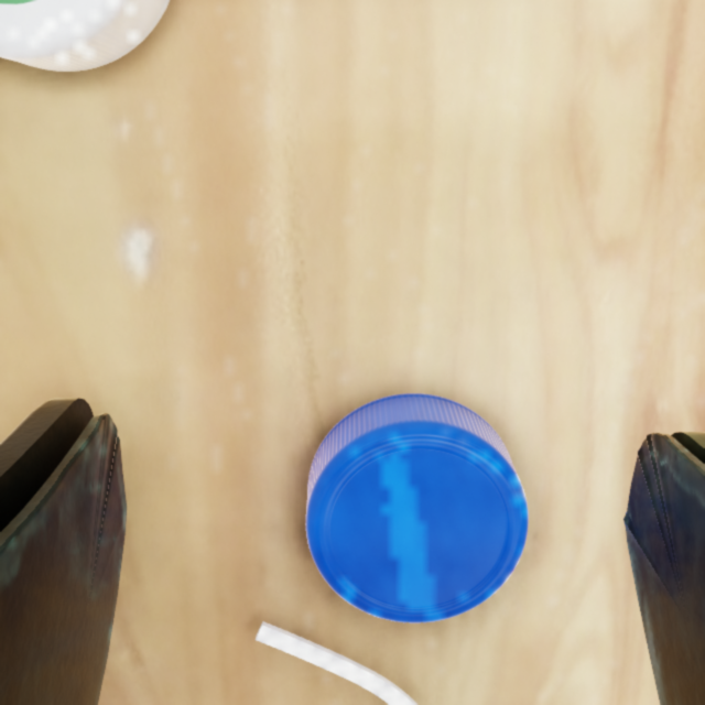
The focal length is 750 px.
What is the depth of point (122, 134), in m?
0.097
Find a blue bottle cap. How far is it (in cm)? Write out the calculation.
Position in the image: (375, 499)
Edge pixels: (417, 393), (417, 623)
Size in pixels = 623 - 393 = 230 px
Actual size ≈ 3.1 cm
Depth = focal length * actual size / size in pixels = 750 * 3.1 / 230 = 10.1 cm
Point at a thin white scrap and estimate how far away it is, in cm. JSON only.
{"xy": [304, 649], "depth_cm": 11.6}
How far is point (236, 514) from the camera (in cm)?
11.2
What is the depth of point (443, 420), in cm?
9.8
